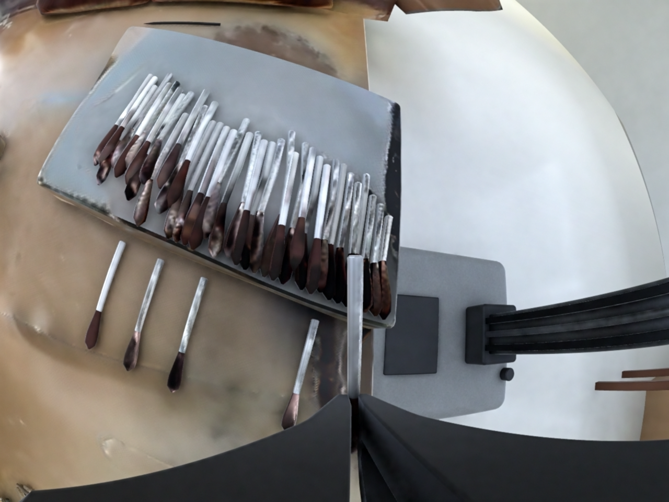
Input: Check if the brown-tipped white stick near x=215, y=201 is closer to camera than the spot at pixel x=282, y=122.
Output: Yes
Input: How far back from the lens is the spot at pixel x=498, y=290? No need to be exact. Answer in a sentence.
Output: The camera sees the spot at pixel x=498, y=290 at a depth of 81 cm.
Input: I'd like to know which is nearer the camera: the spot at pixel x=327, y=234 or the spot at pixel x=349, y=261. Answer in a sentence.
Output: The spot at pixel x=327, y=234 and the spot at pixel x=349, y=261 differ in depth, and the closer of them is the spot at pixel x=349, y=261.
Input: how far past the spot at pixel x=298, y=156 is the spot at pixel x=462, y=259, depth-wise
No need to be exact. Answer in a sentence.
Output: Relative to the spot at pixel x=298, y=156, the spot at pixel x=462, y=259 is further back by 67 cm.
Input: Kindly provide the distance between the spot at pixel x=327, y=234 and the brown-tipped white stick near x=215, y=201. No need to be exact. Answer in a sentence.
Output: The distance from the spot at pixel x=327, y=234 to the brown-tipped white stick near x=215, y=201 is 5 cm.
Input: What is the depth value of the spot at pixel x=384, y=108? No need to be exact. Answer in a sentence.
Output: The camera's distance to the spot at pixel x=384, y=108 comes out to 16 cm.
